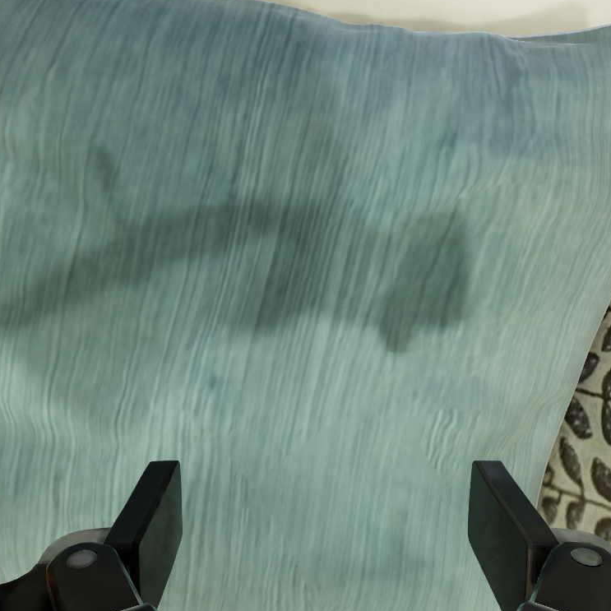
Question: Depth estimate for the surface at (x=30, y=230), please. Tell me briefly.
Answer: Maybe 9.2 inches.

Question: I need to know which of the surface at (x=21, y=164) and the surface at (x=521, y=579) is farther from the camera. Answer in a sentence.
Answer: I'd go with the surface at (x=21, y=164).

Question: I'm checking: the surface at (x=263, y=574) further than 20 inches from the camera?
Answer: no

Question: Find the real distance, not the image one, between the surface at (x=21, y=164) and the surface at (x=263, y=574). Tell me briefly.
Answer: Around 7.3 inches, point to point.

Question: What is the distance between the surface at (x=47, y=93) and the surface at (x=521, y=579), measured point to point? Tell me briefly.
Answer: Just about 9.1 inches.

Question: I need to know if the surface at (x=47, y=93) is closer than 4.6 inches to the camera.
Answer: no

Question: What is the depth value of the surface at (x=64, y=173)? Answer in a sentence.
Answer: It's roughly 9.3 inches from the lens.

